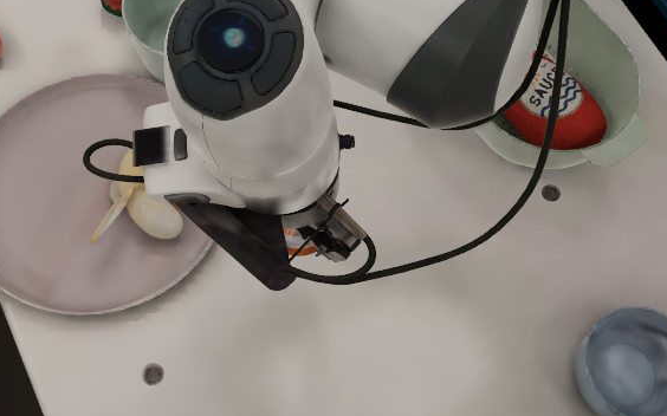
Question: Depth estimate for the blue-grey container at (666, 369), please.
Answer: 861 mm

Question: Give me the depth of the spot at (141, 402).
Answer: 845 mm

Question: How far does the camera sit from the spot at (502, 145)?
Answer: 889 mm

